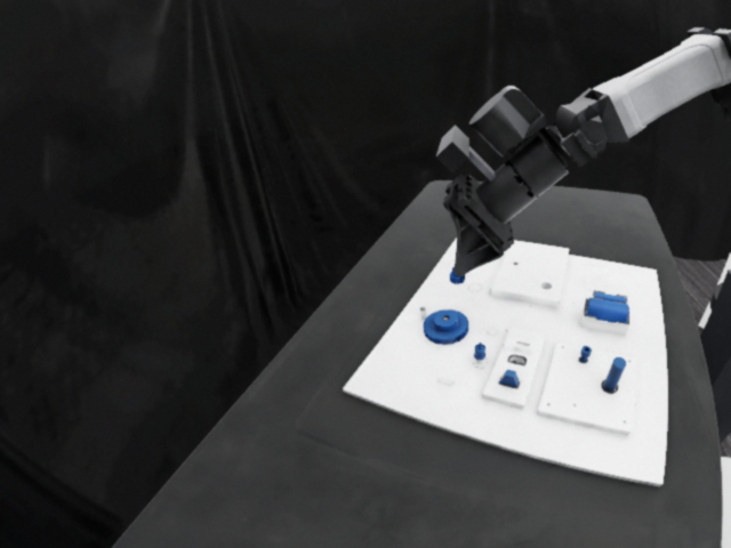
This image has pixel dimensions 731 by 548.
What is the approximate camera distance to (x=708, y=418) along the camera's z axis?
9.81 inches

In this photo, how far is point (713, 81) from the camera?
0.22 m

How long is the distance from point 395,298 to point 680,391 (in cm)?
43.8

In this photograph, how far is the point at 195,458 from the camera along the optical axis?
1.207 ft

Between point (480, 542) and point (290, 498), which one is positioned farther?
point (290, 498)

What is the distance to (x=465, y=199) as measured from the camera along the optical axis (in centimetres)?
38.2

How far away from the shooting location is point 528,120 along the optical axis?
332mm

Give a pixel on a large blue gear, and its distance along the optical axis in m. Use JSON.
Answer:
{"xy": [456, 325], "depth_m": 0.458}

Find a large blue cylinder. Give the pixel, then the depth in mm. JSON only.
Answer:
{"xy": [601, 307], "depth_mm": 395}

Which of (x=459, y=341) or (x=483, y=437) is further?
(x=459, y=341)

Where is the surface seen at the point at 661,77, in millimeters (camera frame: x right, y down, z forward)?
(316, -210, 245)

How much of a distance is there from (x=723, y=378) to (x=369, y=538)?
65.8 centimetres

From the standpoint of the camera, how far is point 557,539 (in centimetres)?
22.2

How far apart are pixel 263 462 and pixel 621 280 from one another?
0.57 m

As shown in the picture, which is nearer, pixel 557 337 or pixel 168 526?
pixel 168 526

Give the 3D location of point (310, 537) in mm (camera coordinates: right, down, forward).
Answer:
(-53, 253, 276)

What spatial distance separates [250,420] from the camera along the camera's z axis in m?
0.41

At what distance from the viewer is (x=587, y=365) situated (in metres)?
0.35

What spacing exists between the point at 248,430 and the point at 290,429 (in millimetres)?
57
